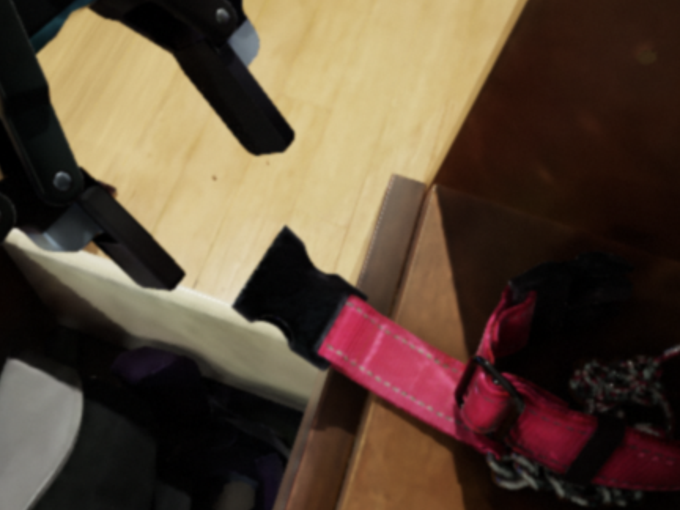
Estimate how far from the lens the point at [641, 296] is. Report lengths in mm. 260
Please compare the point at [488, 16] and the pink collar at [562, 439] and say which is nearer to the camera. pink collar at [562, 439]
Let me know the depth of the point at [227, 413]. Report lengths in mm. 486
